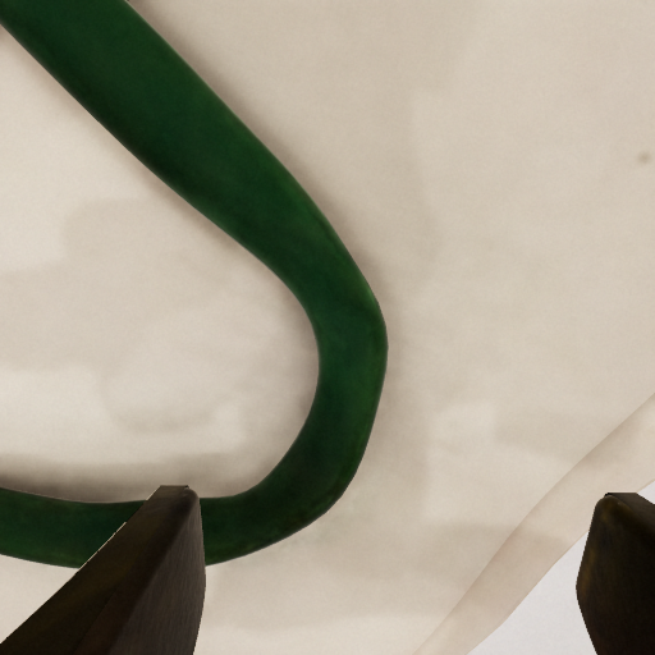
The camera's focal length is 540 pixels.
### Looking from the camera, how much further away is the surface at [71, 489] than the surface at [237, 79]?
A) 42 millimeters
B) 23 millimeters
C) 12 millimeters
A)

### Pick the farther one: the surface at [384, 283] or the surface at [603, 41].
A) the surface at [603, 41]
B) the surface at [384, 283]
B)

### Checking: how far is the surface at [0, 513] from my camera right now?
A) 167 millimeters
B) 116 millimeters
B)

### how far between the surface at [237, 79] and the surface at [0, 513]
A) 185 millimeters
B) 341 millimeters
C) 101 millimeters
C)

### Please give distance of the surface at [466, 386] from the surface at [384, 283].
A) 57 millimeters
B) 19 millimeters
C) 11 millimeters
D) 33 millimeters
D)

